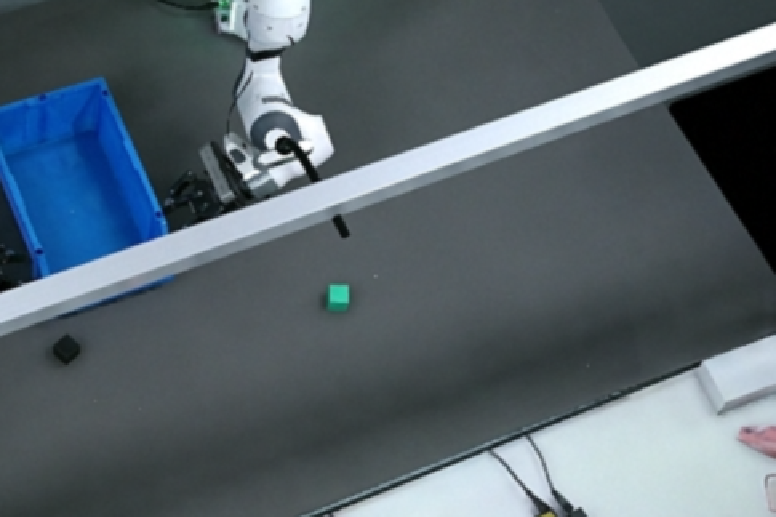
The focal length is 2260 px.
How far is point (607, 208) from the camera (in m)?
4.41
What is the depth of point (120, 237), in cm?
426.3
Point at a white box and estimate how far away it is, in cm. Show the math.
Pixel: (749, 367)
Endpoints: (732, 349), (752, 401)
Span in the image = sqrt((752 - 732)^2 + (401 - 349)^2) = 56 px
Actual span ≈ 10.2 cm
Depth = focal length * actual span / span in the image = 2260 * 10.2 / 56 = 411.6 cm
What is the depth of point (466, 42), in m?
4.58
